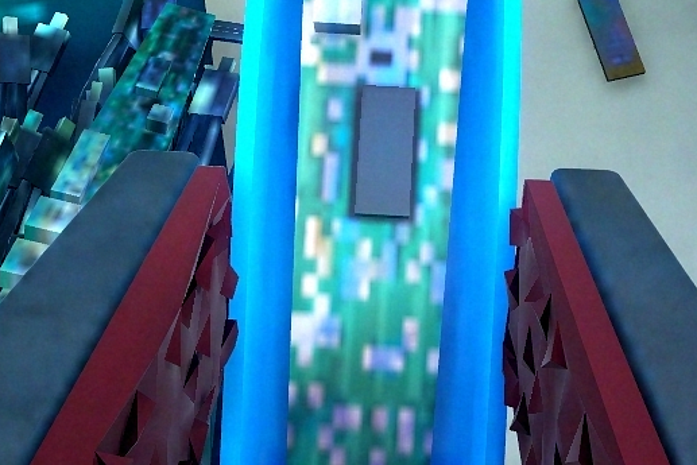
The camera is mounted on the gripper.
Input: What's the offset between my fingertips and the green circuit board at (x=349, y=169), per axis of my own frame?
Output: 0.2 cm to the left / 0.5 cm up / 0.8 cm forward
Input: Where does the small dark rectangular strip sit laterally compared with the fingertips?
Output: 6.3 cm to the right
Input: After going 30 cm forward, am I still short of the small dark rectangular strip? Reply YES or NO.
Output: NO
